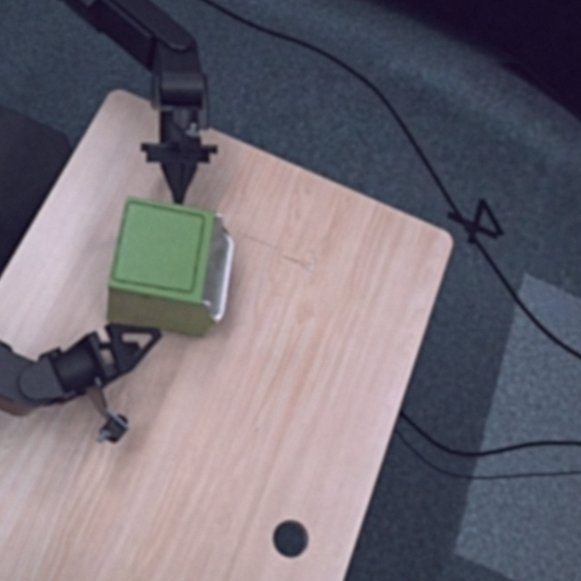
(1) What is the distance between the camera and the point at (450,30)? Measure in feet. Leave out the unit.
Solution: 8.0
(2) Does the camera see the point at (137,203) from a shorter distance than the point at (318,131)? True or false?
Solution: True
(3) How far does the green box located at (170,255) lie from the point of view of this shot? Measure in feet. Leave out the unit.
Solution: 3.9
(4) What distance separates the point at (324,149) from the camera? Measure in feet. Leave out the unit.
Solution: 7.2
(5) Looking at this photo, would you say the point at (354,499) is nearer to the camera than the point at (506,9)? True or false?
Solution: True
